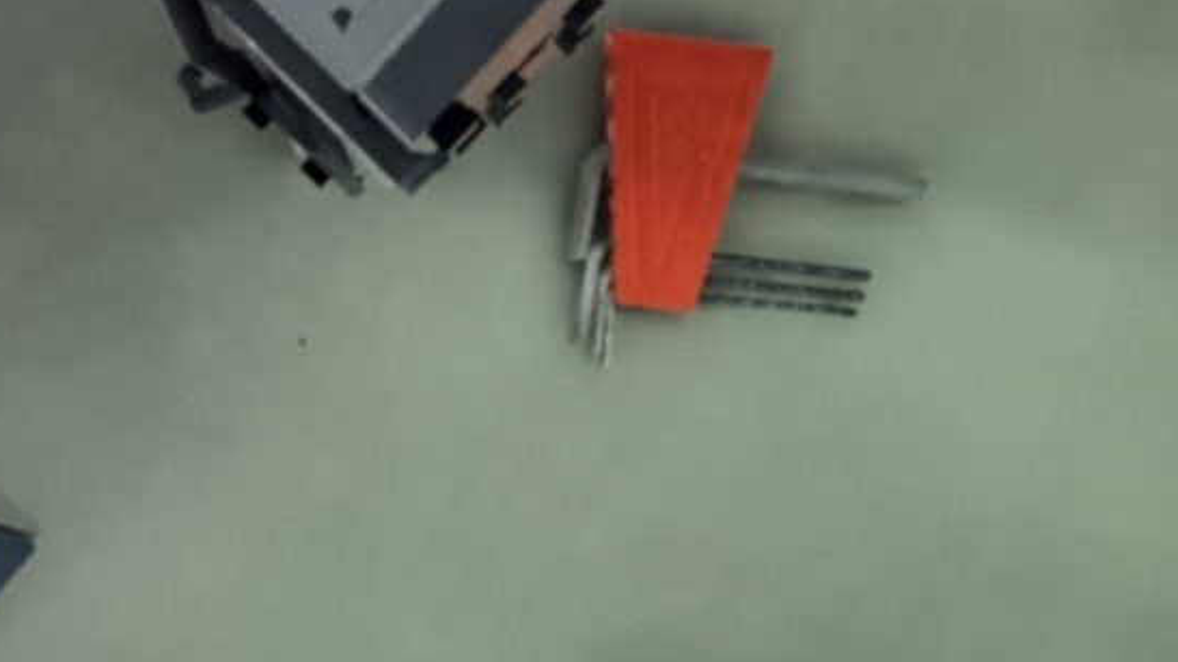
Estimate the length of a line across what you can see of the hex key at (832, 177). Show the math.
Physical size ≈ 3.6 cm
Edges: (739, 166), (927, 189)
Size in the image = √((927 − 739)² + (189 − 166)²) = 189 px
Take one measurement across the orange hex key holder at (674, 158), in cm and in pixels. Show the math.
Physical size ≈ 5.0 cm
Edges: (657, 308), (689, 39)
Size in the image = √((689 − 657)² + (308 − 39)²) = 271 px
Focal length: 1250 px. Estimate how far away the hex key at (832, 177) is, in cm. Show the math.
Distance = focal length × physical size ÷ size in the image = 1250 × 3.6 ÷ 189 = 23.8 cm
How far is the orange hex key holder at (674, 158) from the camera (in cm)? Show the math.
Distance = focal length × physical size ÷ size in the image = 1250 × 5.0 ÷ 271 = 23.1 cm
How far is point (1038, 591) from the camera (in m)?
0.25
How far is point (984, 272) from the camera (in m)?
0.24
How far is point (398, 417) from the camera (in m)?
0.24
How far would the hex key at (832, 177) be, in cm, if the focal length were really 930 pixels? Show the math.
Distance = focal length × physical size ÷ size in the image = 930 × 3.6 ÷ 189 = 17.7 cm
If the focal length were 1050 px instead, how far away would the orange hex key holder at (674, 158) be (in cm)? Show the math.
Distance = focal length × physical size ÷ size in the image = 1050 × 5.0 ÷ 271 = 19.4 cm
